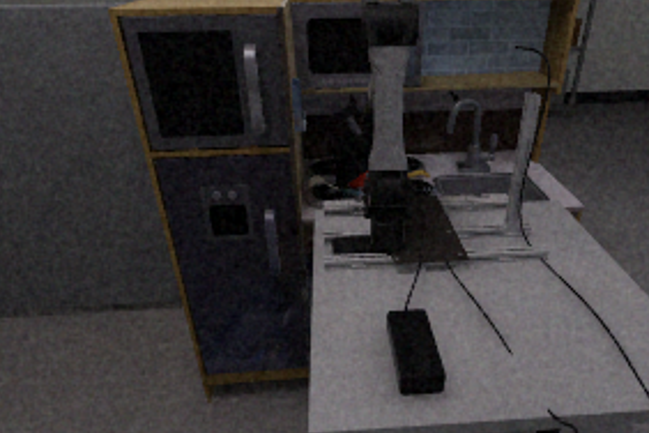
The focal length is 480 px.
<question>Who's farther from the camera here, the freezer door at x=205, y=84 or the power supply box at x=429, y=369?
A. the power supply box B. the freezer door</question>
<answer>B</answer>
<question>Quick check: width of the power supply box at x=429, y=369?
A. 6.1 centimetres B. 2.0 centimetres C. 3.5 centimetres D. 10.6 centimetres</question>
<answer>A</answer>
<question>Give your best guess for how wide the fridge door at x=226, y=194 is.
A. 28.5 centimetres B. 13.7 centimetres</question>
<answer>A</answer>
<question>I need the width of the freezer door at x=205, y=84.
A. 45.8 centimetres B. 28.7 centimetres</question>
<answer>B</answer>
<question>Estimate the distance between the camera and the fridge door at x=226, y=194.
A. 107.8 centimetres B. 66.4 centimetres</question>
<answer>A</answer>
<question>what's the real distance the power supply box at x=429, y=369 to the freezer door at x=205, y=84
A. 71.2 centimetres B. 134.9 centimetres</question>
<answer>A</answer>
